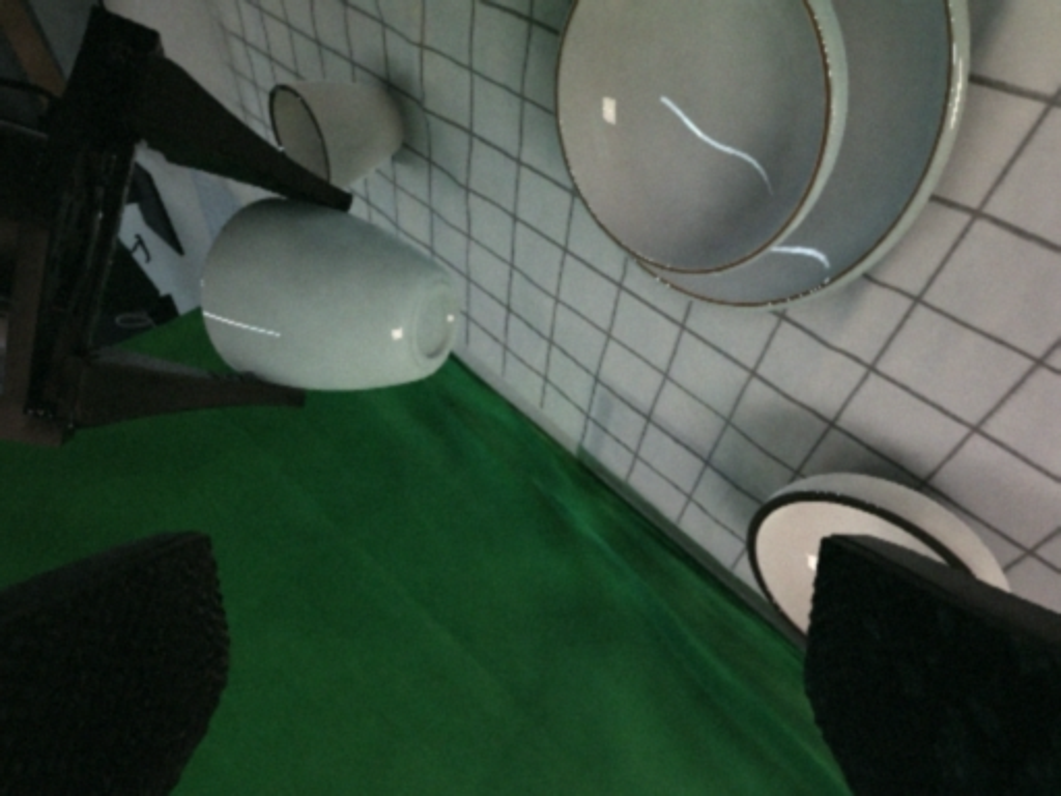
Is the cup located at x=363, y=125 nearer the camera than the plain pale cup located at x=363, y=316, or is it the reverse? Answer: plain pale cup
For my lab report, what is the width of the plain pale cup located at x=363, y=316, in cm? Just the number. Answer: 9.0
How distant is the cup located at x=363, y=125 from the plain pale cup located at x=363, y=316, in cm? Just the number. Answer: 27.6
